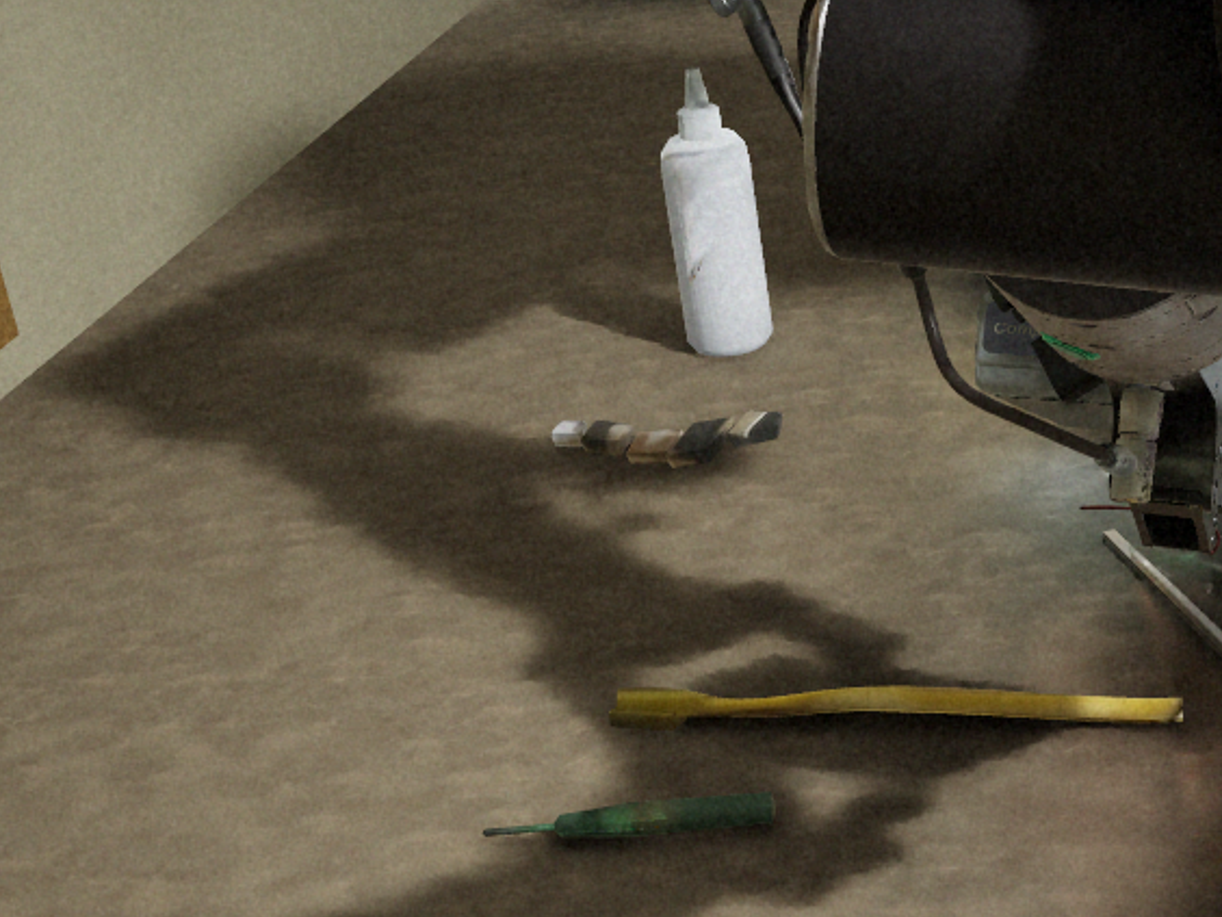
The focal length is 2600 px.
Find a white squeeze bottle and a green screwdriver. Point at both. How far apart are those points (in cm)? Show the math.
White squeeze bottle: at (726, 252), depth ≈ 114.9 cm
Green screwdriver: at (661, 816), depth ≈ 81.1 cm
Difference across the image ≈ 21.8 cm
Depth difference = 114.9 − 81.1 = 33.8 cm
Total distance = √(difference across the image² + depth difference²) = √(21.8² + 33.8²) = 40.2 cm
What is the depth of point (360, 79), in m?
1.81
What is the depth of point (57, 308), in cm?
141.5
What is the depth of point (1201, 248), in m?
0.41
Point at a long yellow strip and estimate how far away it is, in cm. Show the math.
Position in the image: (670, 716)
Opposite edges: (611, 709), (1182, 704)
Span in the image = √((1182 − 611)² + (709 − 704)²) = 571 px
Actual span ≈ 19.3 cm
Distance = focal length × actual span ÷ span in the image = 2600 × 19.3 ÷ 571 = 87.9 cm
